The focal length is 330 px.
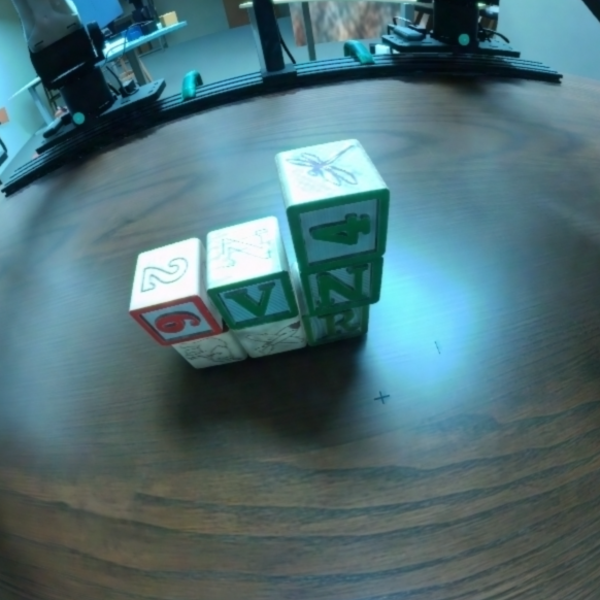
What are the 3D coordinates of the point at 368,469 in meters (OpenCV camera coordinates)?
(0.029, 0.072, 0.127)

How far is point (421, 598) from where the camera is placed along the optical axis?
9.1cm

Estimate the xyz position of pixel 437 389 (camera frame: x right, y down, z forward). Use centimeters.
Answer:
(6.4, 4.1, 14.2)

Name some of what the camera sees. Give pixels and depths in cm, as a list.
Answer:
- block (257, 290): 12.1 cm

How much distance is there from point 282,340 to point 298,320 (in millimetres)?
17

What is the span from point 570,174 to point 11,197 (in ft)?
2.29

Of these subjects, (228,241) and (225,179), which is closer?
(228,241)

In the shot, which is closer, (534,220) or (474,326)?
(474,326)

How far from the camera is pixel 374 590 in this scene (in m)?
0.10

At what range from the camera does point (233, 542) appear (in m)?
0.12

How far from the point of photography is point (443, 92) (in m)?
0.31

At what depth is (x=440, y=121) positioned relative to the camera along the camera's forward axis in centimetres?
27.3

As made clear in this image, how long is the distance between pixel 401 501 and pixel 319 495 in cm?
3.5

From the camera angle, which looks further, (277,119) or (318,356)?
(277,119)

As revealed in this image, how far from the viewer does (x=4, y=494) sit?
12.8 centimetres

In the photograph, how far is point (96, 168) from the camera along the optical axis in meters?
0.32

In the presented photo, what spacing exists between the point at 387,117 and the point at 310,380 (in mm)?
265

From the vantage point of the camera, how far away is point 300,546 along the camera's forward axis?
11.2cm
